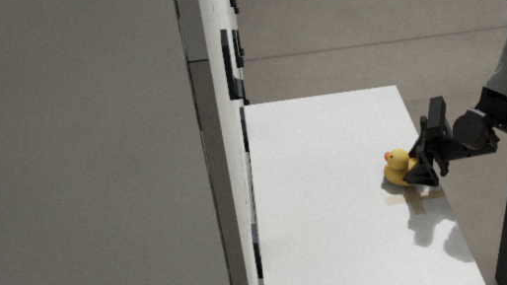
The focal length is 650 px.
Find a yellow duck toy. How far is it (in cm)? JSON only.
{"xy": [395, 164], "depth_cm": 135.7}
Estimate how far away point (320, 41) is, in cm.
333.8
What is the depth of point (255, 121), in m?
1.593
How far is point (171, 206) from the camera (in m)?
0.727
